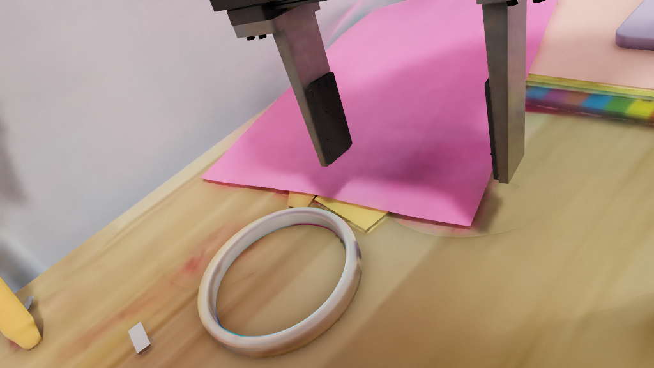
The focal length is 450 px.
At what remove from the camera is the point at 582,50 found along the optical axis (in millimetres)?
294

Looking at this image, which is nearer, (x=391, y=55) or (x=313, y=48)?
(x=313, y=48)

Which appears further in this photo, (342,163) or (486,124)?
(342,163)

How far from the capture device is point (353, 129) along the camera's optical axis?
324 mm

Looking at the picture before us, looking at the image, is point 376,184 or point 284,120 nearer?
point 376,184

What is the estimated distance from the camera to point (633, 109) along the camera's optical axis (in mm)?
249

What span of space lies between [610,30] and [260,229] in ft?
0.859

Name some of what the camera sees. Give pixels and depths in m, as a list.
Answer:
- white ring (337,301): 0.213 m

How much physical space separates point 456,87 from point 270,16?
0.153 meters

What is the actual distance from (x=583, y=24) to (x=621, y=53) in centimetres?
4.8

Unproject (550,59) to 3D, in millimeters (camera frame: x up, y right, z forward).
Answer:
(81, 146, 298)

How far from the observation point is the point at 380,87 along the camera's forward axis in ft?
1.140

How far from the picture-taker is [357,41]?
0.439 m

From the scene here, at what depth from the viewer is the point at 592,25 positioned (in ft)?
1.018

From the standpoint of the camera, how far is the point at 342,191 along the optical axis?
279mm

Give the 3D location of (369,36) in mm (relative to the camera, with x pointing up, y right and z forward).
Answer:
(142, 41, 438)

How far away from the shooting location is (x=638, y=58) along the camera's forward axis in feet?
0.885

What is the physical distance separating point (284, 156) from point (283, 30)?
13.1 centimetres
